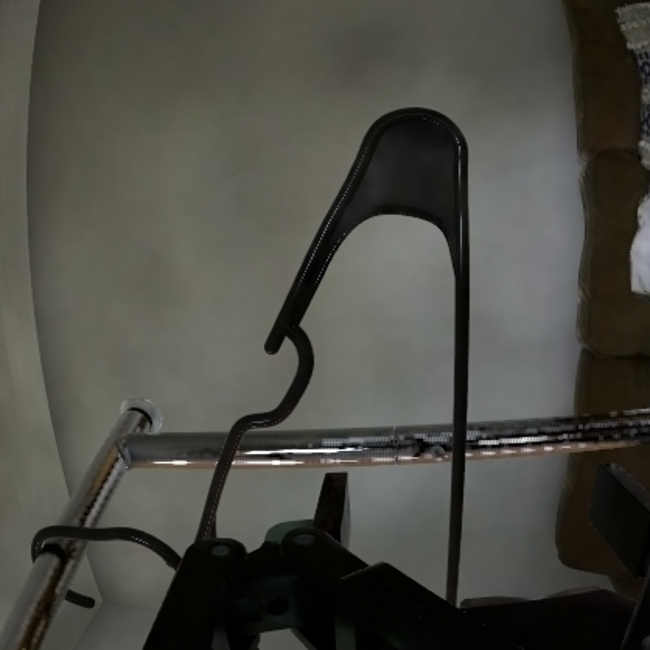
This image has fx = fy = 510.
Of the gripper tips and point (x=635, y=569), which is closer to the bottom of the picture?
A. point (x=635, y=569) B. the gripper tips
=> A
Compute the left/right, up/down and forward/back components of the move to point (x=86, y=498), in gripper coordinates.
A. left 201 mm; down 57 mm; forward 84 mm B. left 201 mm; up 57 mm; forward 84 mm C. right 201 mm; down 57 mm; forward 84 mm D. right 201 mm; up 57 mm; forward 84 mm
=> A
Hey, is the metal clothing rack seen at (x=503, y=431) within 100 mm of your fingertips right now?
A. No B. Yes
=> A
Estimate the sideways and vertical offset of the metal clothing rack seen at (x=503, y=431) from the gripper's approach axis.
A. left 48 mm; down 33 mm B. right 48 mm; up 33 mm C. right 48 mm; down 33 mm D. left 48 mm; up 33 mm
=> C
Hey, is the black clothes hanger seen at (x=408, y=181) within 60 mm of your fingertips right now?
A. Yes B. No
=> B
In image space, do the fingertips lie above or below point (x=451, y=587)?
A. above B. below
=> A
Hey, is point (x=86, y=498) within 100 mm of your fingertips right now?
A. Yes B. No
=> B
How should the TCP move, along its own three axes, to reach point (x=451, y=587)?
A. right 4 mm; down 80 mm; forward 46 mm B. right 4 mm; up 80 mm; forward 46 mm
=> A
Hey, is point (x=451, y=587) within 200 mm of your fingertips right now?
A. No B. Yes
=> B
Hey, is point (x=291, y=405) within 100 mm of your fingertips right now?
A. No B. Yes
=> B
